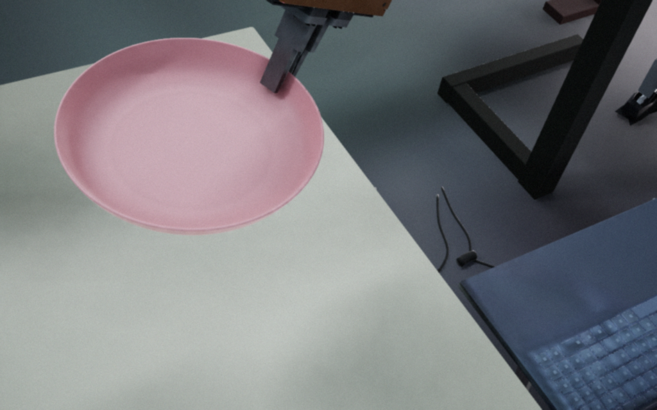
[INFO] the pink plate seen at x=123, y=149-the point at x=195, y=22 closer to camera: pink plate seen at x=123, y=149
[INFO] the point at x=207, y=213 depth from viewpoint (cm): 58.1
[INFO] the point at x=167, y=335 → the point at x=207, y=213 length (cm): 20.9
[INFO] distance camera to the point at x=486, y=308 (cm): 99.1
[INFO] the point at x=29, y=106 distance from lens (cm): 90.7
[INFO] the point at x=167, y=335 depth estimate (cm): 74.7
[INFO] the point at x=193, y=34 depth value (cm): 218.6
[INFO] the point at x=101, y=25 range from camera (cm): 216.0
